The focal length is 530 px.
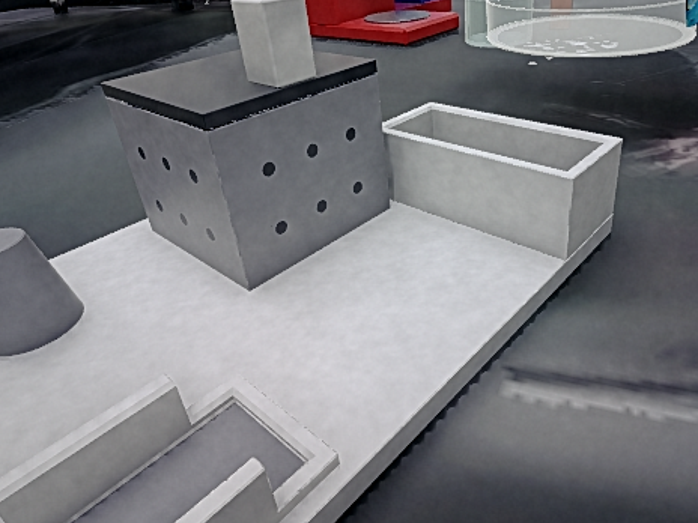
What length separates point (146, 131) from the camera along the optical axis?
15.3cm

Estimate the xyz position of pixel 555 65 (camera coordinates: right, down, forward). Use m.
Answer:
(0.145, -0.138, 0.346)

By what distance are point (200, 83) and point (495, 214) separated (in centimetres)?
9.2

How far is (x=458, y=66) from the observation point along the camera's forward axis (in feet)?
1.208

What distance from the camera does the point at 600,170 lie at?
142mm

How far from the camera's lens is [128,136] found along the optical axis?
0.165m

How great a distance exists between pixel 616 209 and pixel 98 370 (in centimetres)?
16.5

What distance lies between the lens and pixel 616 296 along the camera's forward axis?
142 millimetres

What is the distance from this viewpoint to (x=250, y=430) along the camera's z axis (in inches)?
4.45

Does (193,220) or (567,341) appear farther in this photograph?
(193,220)

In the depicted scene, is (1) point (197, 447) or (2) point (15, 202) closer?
(1) point (197, 447)

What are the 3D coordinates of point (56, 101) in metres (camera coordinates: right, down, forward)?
(-0.213, -0.121, 0.411)

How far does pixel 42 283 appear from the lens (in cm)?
14.3

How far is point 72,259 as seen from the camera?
0.181 metres

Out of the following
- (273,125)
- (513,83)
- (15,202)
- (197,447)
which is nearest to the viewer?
(197,447)

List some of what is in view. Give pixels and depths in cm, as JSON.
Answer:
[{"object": "clear petri dish", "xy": [591, 18], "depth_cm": 18.3}]

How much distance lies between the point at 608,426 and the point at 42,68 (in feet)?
1.868

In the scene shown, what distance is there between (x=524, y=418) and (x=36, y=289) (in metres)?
0.121
